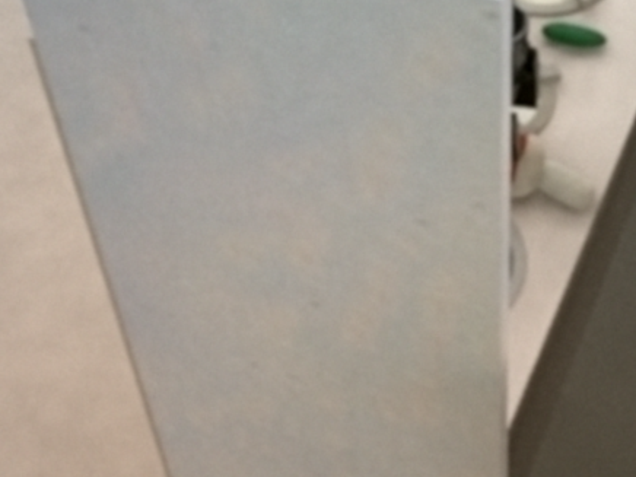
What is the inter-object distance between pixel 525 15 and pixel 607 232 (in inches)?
11.49

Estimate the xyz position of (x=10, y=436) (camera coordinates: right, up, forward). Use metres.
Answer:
(-0.368, -0.238, 1.834)

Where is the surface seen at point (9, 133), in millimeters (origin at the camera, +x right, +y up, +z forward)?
(-437, 149, 2162)

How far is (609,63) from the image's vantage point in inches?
51.23

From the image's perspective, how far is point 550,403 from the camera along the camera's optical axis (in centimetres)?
127.4

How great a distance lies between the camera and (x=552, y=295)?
115.1 cm

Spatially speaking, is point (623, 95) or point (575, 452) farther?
point (623, 95)

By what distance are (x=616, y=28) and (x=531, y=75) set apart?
0.195 m

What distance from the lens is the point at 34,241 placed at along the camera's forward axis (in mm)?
2029

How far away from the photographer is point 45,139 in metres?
2.148

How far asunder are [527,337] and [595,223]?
14.5 cm

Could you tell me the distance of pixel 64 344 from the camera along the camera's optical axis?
1.915 metres

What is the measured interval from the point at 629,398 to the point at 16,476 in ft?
3.375

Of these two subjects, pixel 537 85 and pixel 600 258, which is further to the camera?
pixel 600 258

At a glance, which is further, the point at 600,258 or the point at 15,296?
the point at 15,296

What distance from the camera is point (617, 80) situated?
128.7cm

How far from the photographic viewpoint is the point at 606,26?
4.363 feet
